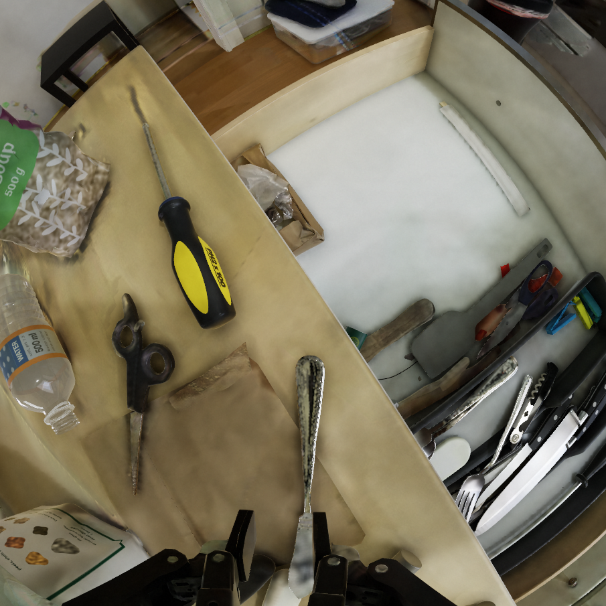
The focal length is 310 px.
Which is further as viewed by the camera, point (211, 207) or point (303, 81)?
point (303, 81)

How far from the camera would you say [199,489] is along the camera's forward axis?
19.6 centimetres

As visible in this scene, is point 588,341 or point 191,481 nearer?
point 191,481

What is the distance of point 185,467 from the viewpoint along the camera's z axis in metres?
0.198

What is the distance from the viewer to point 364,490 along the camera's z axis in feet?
0.585

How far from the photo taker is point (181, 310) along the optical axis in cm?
20.5

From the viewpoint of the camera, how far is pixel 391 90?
0.386 meters

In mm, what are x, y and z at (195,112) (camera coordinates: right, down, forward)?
(-519, -931, 1235)

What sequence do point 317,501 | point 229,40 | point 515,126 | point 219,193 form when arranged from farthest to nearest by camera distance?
1. point 229,40
2. point 515,126
3. point 219,193
4. point 317,501

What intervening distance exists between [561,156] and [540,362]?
0.272 m

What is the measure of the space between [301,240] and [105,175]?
0.724 feet

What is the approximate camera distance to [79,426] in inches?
8.67

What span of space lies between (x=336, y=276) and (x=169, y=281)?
0.223 meters

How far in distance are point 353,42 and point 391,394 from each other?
1.558 metres

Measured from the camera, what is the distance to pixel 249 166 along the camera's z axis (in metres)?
0.314

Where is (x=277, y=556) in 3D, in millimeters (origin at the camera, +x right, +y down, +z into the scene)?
(-20, 198, 183)

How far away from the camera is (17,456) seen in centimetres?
24.3
